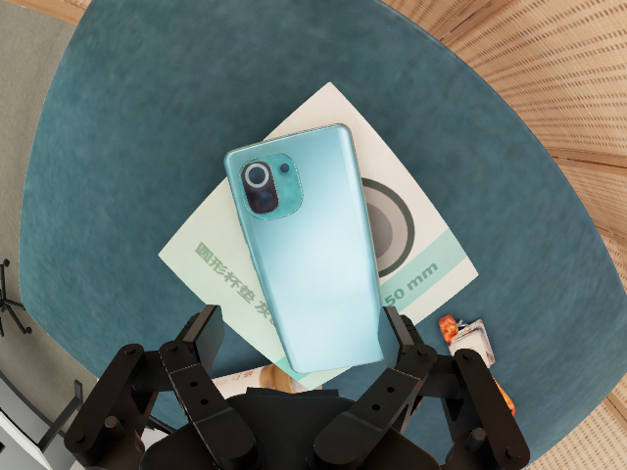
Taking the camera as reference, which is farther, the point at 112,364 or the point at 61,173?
the point at 61,173

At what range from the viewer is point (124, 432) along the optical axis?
6.0cm

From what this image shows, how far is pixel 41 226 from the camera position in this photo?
0.941ft

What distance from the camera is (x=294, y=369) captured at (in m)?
0.194

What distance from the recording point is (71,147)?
0.827 ft

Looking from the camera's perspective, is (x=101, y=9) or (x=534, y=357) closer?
(x=101, y=9)

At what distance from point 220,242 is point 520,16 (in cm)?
64.7

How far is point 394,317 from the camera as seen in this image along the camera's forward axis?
0.127 m

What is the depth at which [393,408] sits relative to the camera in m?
0.068

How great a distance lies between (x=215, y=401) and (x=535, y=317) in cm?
42.0

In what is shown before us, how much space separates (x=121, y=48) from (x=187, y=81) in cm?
11.0

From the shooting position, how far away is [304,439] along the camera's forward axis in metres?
0.064

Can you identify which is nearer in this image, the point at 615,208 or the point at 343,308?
the point at 343,308

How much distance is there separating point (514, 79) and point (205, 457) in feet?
2.847

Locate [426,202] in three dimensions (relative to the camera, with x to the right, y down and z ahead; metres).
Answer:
(0.069, -0.020, 0.162)

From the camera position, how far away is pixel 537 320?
0.303 meters

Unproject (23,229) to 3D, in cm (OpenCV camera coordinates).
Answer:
(-48.3, -0.9, 29.0)
